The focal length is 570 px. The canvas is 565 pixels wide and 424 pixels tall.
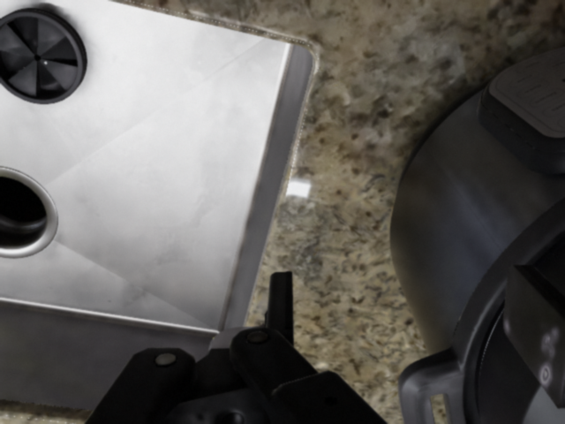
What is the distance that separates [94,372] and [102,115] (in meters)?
0.271

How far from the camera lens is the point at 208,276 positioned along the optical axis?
659 mm

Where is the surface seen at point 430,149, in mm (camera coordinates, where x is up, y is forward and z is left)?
(40, 369, -96)

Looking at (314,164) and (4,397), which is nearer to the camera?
(314,164)

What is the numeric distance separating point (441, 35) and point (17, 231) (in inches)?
20.56

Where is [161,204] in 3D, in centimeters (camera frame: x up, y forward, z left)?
(0.8, 61.5, 13.2)

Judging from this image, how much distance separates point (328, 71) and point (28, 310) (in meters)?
0.471

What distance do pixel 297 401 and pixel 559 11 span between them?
387 millimetres

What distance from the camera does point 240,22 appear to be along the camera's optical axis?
378mm

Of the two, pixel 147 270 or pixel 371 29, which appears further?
pixel 147 270

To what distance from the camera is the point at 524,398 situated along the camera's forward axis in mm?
237

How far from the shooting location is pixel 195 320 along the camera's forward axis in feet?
2.261

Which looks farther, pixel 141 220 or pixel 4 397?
pixel 141 220

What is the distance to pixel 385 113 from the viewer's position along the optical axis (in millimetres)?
414

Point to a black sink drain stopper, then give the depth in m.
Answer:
[63,55], 0.529 m

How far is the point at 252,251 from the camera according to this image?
22.00 inches

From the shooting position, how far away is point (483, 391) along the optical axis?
0.276 m

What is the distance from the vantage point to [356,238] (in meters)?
0.464
